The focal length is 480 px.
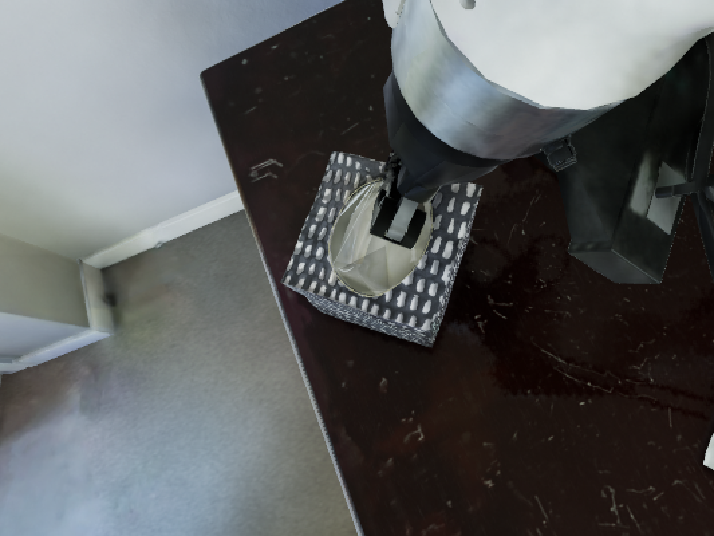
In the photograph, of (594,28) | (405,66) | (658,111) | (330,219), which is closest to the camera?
(594,28)

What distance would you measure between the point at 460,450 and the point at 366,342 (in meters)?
0.125

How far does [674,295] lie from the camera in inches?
16.45

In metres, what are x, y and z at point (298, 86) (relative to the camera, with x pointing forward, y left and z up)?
(0.535, 0.067, 0.204)

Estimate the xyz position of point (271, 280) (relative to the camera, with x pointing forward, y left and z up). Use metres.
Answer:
(0.487, 0.088, -0.013)

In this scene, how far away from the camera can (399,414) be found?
432 mm

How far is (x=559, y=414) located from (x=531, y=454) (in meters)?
0.042

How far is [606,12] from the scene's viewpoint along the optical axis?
107 millimetres

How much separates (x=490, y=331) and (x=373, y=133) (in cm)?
23.6

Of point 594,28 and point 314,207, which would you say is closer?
point 594,28

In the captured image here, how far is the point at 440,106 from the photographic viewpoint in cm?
16.9

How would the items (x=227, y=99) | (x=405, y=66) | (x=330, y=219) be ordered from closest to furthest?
(x=405, y=66) < (x=330, y=219) < (x=227, y=99)

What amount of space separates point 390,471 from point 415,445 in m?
0.032

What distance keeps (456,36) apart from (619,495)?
39.7 centimetres

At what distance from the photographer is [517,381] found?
0.422 meters

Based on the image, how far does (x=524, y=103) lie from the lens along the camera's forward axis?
0.145 metres

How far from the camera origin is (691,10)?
100 millimetres

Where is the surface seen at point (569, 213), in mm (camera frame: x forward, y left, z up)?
(204, -90, 23)

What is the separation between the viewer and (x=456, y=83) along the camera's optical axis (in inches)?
6.02

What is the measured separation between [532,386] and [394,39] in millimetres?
334

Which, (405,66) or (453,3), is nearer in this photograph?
(453,3)

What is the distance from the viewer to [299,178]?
0.506 m
